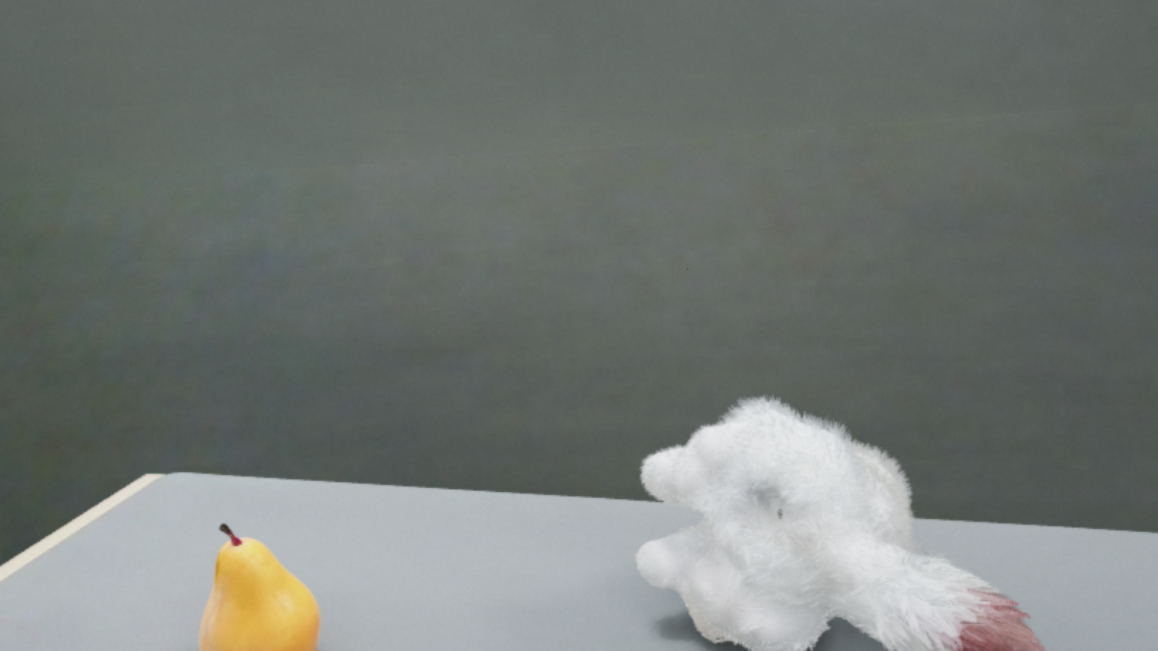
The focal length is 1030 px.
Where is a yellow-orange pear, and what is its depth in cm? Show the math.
Pixel: (263, 619)
Edge pixels: (207, 602), (320, 623)
Size in pixels = sqrt((320 - 207)^2 + (623 - 602)^2) = 115 px
Physical size: about 6.7 cm
Depth = focal length * physical size / size in pixels = 1030 * 6.7 / 115 = 60.0 cm
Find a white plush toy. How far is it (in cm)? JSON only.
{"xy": [775, 555], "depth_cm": 56.8}
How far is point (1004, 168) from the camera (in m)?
0.861
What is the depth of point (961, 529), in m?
0.755
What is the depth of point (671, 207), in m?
0.934
